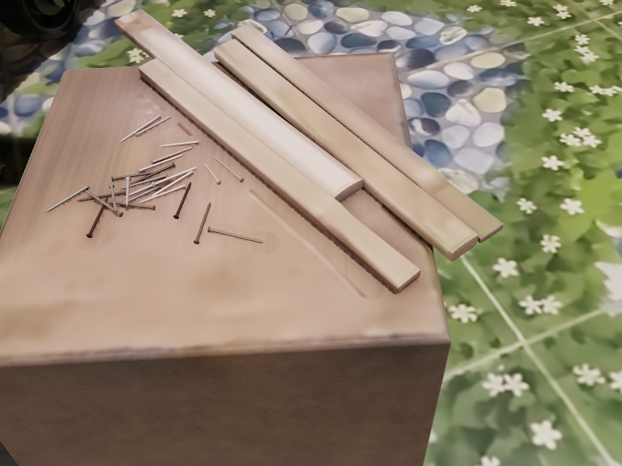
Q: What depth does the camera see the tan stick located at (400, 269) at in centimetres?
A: 29.9 cm
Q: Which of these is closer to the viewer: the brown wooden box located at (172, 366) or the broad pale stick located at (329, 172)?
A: The brown wooden box
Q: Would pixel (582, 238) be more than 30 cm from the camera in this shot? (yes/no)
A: Yes
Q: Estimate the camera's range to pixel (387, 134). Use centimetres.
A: 36.2 cm
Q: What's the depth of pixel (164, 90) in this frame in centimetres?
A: 39.8 cm
